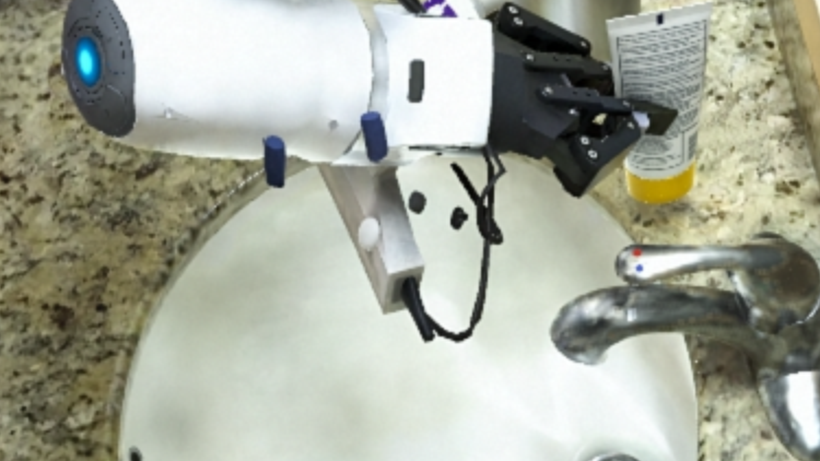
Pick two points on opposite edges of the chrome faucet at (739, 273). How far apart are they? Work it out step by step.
True size ~ 9.9 cm
Opposite edges: (661, 244), (817, 302)
Size in the image = sqrt((817 - 661)**2 + (302 - 244)**2) = 166 px
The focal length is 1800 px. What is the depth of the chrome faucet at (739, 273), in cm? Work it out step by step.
Depth = focal length * true size / size in the image = 1800 * 9.9 / 166 = 107.3 cm
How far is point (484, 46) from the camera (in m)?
0.883
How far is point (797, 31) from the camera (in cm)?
115.8
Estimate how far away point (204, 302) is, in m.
1.194
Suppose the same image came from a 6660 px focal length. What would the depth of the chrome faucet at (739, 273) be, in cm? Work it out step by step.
Depth = focal length * true size / size in the image = 6660 * 9.9 / 166 = 397.2 cm
